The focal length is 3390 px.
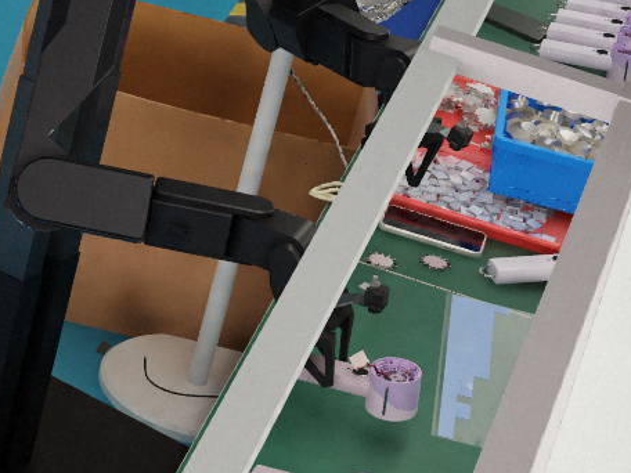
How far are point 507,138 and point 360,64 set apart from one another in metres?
0.36

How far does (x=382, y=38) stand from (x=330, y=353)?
1.905 ft

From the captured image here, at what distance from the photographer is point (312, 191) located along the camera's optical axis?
15.880ft

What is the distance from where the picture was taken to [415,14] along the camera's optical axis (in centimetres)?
617.0

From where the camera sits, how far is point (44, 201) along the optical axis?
4.14 metres

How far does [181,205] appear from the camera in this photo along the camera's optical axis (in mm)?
4182

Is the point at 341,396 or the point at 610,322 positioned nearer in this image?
the point at 610,322

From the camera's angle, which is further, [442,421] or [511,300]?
[511,300]

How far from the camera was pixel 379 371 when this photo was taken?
13.927 ft

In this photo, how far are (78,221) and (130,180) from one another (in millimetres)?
82

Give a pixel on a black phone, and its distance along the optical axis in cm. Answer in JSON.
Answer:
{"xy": [472, 238], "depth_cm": 483.0}

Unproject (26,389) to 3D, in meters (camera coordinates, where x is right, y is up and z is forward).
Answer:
(-0.408, -0.216, 4.798)

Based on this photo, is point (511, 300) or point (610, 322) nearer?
point (610, 322)

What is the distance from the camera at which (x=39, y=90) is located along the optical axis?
163.91 inches

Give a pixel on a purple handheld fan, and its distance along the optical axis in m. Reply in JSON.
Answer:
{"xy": [383, 379], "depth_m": 4.207}

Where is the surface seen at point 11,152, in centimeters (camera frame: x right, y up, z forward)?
(-40.9, 11.3, 457.1)

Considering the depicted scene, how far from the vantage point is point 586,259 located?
264.0 centimetres

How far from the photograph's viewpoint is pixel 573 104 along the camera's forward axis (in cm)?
295.1

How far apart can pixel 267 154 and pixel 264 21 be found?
68.5 centimetres
